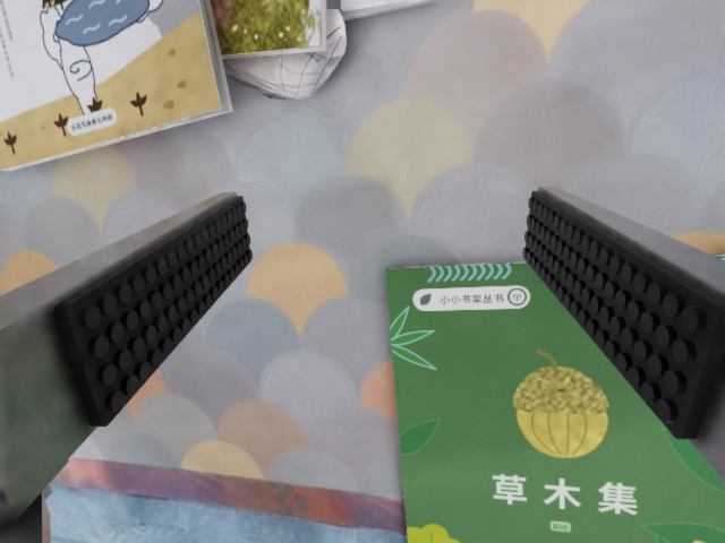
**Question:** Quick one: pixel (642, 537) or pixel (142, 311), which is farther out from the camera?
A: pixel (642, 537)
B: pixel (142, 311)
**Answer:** A

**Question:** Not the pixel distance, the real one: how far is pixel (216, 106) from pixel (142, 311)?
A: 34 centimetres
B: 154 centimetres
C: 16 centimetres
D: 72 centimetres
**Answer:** C

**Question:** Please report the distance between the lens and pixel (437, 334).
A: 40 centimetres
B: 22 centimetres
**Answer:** B

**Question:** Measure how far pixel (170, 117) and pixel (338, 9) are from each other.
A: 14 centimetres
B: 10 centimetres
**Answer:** B

